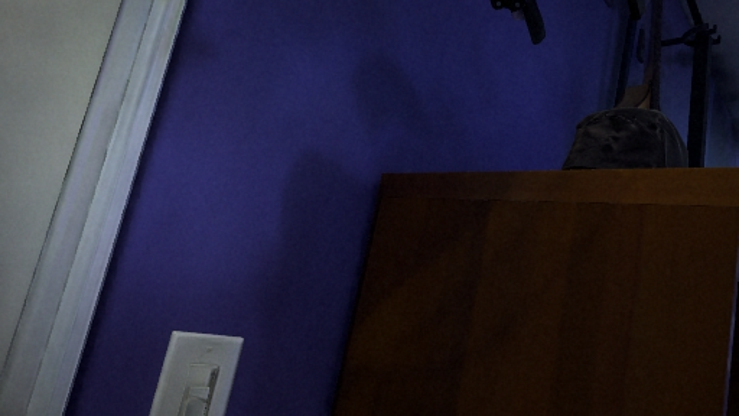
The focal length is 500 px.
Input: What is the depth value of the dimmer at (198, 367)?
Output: Around 49.4 centimetres.
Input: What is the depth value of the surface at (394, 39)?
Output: Around 69.7 centimetres.
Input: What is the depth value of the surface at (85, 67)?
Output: Around 42.3 centimetres.
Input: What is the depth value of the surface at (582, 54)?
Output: Around 115.4 centimetres.
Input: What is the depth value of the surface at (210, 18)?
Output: Around 50.2 centimetres.
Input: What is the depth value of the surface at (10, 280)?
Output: Around 39.1 centimetres.
